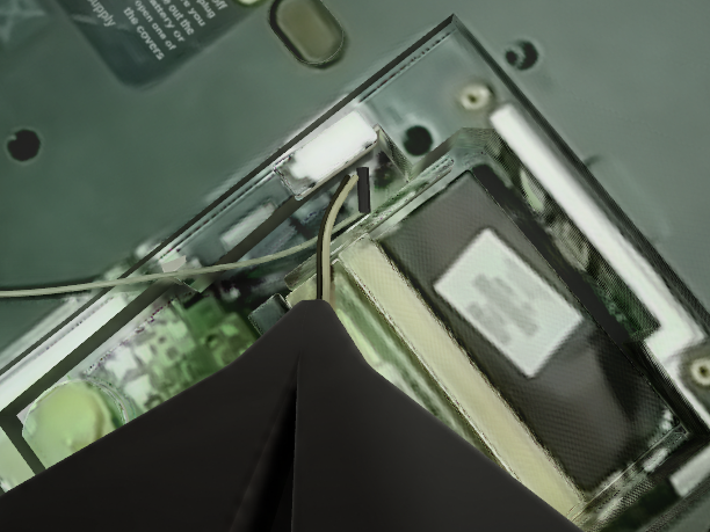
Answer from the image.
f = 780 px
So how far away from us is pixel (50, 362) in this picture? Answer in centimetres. Maybe 15 centimeters.
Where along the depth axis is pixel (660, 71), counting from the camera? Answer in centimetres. Somewhere near 15 centimeters.
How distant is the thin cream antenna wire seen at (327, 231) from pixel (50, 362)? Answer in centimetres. Estimated: 6 centimeters.
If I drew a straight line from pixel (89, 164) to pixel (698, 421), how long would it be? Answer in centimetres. They're about 13 centimeters apart.
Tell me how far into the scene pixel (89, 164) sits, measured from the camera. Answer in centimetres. Roughly 15 centimeters.
